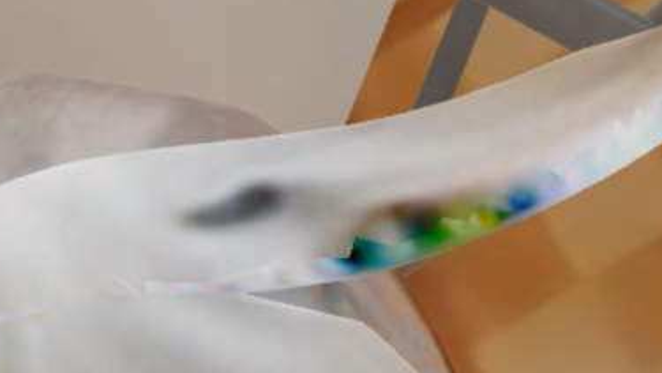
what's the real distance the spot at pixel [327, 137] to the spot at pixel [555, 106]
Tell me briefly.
~4.4 centimetres
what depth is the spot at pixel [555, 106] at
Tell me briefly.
Somewhere near 42.1 centimetres.
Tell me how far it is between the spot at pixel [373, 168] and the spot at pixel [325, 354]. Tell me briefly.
Best guess: 3.8 centimetres.
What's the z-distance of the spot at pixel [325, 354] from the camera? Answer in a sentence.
The depth is 41.0 centimetres.
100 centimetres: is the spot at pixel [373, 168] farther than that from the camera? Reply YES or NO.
NO.
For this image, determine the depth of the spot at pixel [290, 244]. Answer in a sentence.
I'd estimate 41.6 centimetres.
